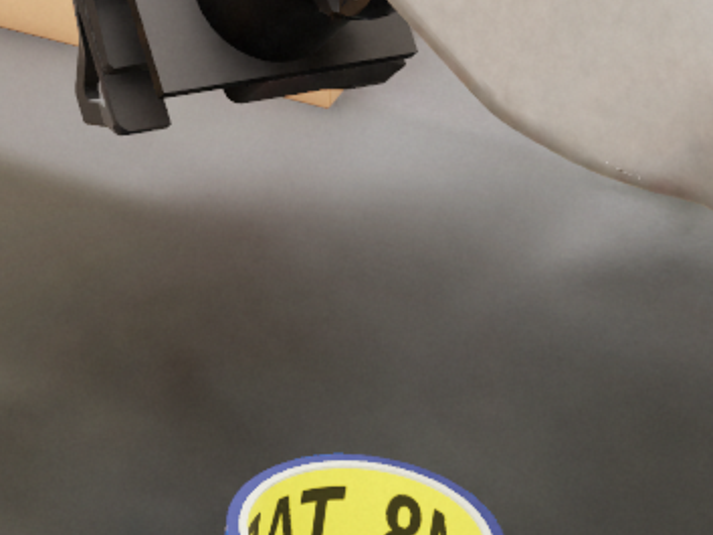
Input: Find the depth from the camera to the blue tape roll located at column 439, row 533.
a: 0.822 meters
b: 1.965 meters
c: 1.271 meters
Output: a: 0.822 meters
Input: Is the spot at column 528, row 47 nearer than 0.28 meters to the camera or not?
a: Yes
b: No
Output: b: No
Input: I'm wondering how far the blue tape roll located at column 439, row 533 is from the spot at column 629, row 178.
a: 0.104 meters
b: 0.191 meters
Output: b: 0.191 meters
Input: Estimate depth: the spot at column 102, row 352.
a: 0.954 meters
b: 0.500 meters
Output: a: 0.954 meters
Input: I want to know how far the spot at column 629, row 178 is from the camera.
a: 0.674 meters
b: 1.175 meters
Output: a: 0.674 meters
